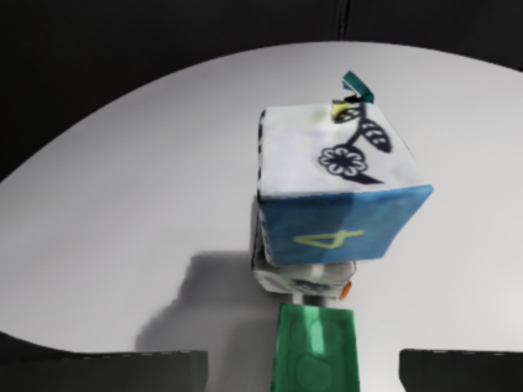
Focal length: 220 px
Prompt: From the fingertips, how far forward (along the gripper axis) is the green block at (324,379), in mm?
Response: That'd be 46 mm.

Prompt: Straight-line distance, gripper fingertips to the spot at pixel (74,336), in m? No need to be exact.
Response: Something like 0.25 m.

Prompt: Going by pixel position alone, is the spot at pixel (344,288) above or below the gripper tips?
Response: The spot at pixel (344,288) appears above the gripper tips in the camera image.

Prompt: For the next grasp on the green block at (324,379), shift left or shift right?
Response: It's right for the green block at (324,379).

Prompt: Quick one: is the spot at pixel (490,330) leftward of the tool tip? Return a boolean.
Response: false

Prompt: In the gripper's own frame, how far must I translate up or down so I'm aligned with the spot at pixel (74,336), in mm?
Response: It's 87 mm down.

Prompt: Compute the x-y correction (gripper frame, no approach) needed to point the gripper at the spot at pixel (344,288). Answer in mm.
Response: Go 40 mm right and 24 mm down.

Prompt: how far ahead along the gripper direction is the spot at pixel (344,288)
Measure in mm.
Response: I'd say 88 mm.

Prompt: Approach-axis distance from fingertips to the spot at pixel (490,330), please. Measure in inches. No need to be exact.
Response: 4 in more.

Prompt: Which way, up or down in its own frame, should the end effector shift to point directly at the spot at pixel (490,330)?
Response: The gripper should go down.

